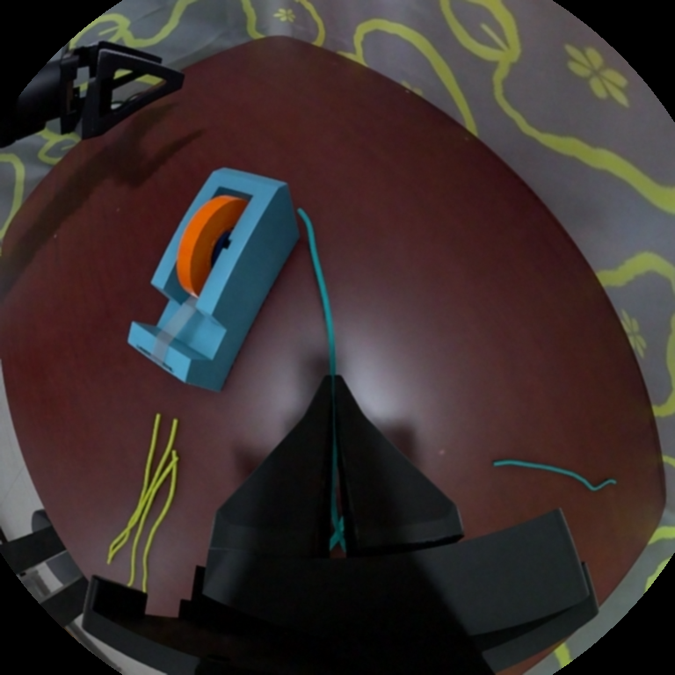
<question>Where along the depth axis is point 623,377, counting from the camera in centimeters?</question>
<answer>About 16.1 cm from the camera.</answer>
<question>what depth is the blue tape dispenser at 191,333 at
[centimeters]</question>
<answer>Looks like 13.3 cm.</answer>
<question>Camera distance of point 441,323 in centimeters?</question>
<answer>Roughly 16.7 cm.</answer>
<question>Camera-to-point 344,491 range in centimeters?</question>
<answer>The camera is 8.7 cm from point 344,491.</answer>
